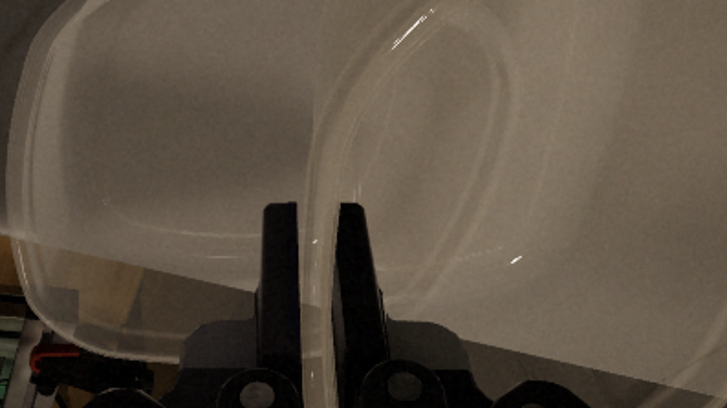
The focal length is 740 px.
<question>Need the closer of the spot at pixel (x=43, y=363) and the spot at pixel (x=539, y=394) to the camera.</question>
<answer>The spot at pixel (x=539, y=394)</answer>
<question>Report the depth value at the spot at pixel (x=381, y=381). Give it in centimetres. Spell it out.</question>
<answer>Eleven centimetres</answer>
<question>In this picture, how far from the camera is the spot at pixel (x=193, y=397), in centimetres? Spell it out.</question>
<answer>Eleven centimetres</answer>
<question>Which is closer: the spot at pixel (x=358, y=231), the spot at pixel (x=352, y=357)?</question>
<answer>The spot at pixel (x=352, y=357)</answer>
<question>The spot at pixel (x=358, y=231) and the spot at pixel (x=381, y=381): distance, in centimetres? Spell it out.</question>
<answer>Three centimetres</answer>
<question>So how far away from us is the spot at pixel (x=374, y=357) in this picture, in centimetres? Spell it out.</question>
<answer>Eleven centimetres</answer>
